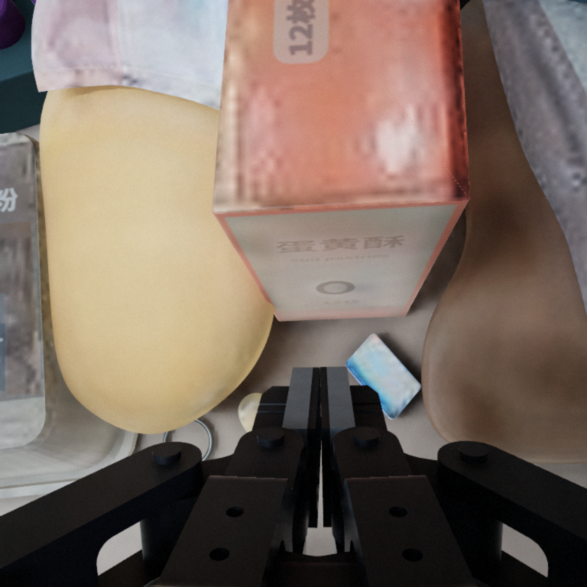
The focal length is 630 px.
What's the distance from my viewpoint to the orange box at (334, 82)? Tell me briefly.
The estimated depth of the orange box at (334, 82) from the camera is 6.4 inches.
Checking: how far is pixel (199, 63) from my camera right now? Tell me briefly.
Pixel (199, 63) is at a depth of 9.7 inches.
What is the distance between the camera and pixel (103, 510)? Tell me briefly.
Relative to the camera, pixel (103, 510) sits at a depth of 3.8 inches.
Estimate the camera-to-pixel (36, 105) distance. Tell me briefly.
The range from the camera to pixel (36, 105) is 13.2 inches.
